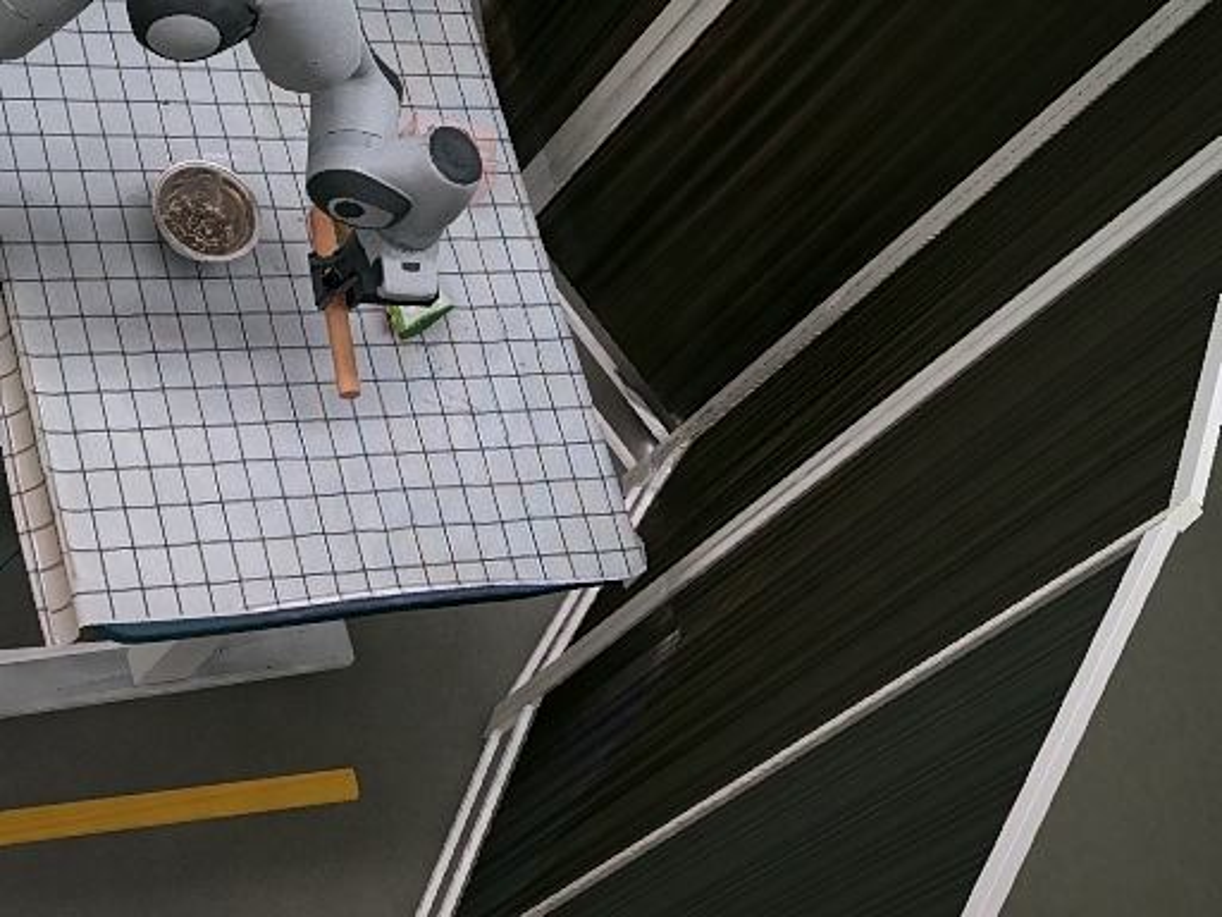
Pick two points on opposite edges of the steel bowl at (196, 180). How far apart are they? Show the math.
Actual span ~ 13.1 cm
Opposite edges: (152, 211), (260, 211)
Span in pixels = 260 - 152 = 108 px
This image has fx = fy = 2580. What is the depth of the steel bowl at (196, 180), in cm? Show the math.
Depth = focal length * actual span / span in pixels = 2580 * 13.1 / 108 = 312.9 cm
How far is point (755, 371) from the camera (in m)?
3.764
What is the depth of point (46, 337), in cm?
287.3
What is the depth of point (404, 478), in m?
3.019
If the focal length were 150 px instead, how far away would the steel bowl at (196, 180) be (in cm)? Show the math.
Depth = focal length * actual span / span in pixels = 150 * 13.1 / 108 = 18.2 cm
